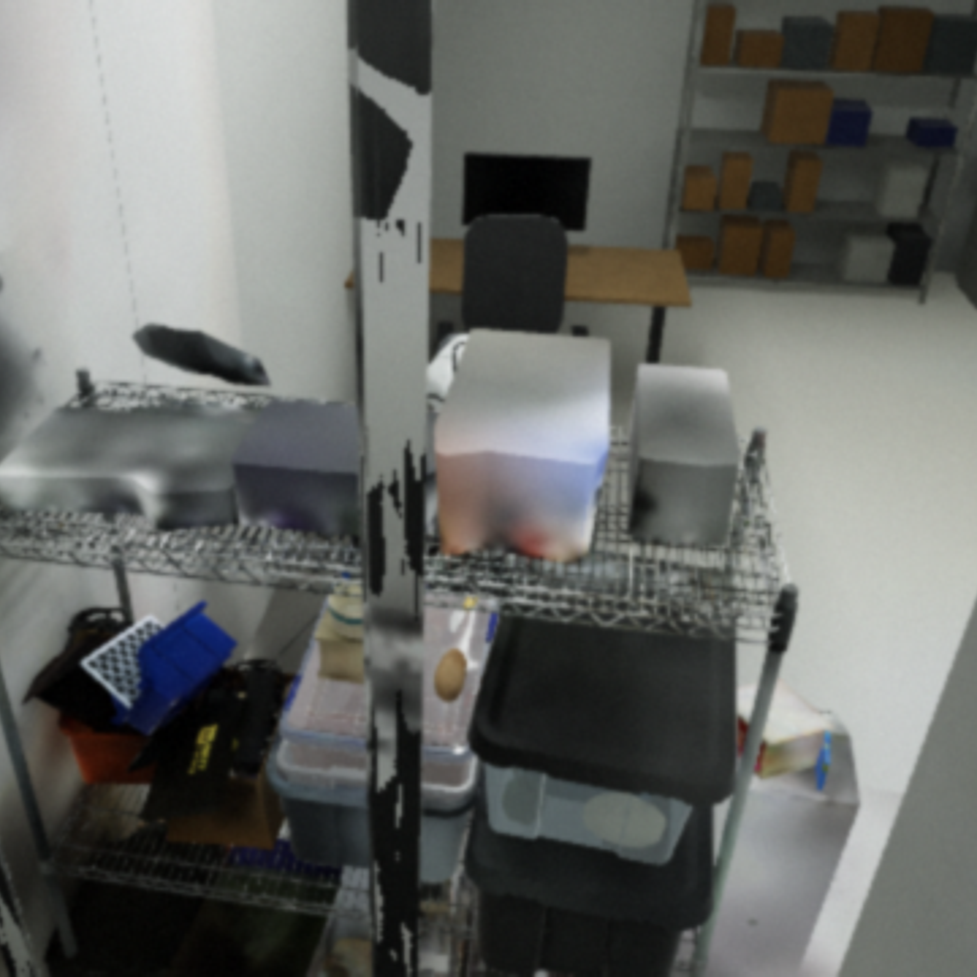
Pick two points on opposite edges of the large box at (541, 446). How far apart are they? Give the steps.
True size ≈ 25.8 cm
Edge pixels: (434, 440), (607, 451)
Size in the image = √((607 - 434)² + (451 - 440)²) = 173 px
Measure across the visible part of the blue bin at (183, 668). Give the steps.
True size ≈ 14.6 cm
Edge pixels: (143, 643), (192, 697)
Size in the image = √((192 - 143)² + (697 - 643)²) = 73 px
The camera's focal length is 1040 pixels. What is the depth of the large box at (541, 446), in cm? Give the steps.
Distance from the camera = focal length · true size / size in the image = 1040 · 25.8 / 173 = 155.1 cm
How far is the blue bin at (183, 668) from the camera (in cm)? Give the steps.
Distance from the camera = focal length · true size / size in the image = 1040 · 14.6 / 73 = 208.0 cm
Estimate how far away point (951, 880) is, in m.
0.795
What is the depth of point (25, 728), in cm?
215.3
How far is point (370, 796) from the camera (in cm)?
101.0
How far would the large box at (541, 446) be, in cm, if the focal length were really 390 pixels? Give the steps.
Distance from the camera = focal length · true size / size in the image = 390 · 25.8 / 173 = 58.2 cm
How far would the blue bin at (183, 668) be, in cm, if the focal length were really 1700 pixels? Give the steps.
Distance from the camera = focal length · true size / size in the image = 1700 · 14.6 / 73 = 340.0 cm
